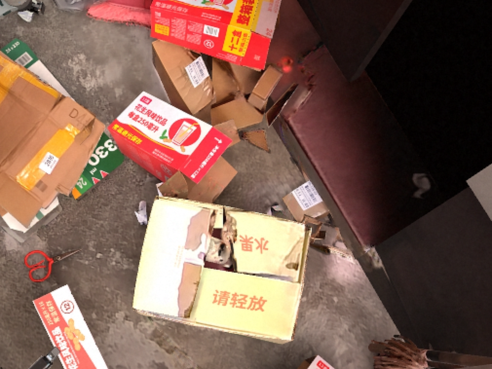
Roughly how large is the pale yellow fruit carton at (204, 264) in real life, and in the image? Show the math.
Actual size ≈ 47.5 cm
Edge pixels: (142, 251), (303, 286)
Size in pixels = √((303 - 142)² + (286 - 251)²) = 165 px
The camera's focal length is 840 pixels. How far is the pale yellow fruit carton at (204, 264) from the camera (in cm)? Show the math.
Distance = focal length × actual size / size in pixels = 840 × 47.5 / 165 = 241.8 cm
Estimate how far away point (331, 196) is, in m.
2.672
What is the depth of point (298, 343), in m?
2.689
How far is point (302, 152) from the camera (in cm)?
272.5
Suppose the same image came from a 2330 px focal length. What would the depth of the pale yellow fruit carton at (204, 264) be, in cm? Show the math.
Distance = focal length × actual size / size in pixels = 2330 × 47.5 / 165 = 670.8 cm
